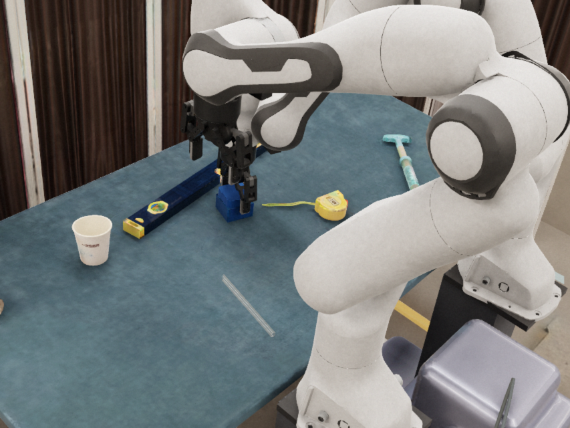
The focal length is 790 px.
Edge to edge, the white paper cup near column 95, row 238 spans 0.06 m.
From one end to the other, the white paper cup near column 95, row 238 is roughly 0.10 m.
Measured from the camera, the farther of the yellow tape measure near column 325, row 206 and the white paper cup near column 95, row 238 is the yellow tape measure.
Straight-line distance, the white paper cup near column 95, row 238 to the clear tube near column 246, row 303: 0.31 m.
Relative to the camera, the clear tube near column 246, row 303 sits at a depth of 1.51 m.
